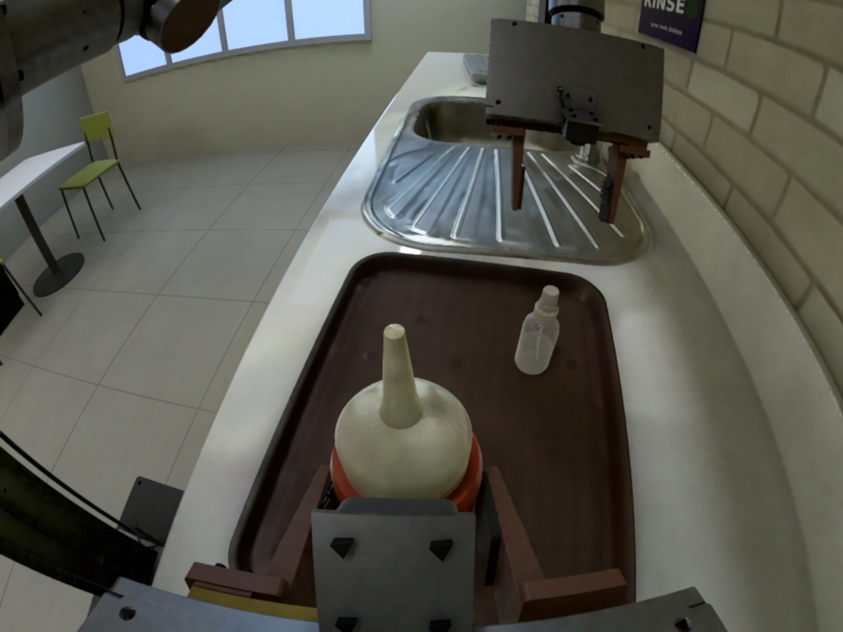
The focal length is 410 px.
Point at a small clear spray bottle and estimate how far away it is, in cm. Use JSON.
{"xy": [528, 351], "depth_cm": 37.4}
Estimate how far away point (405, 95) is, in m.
1.140
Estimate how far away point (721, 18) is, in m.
0.388
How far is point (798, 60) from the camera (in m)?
0.262
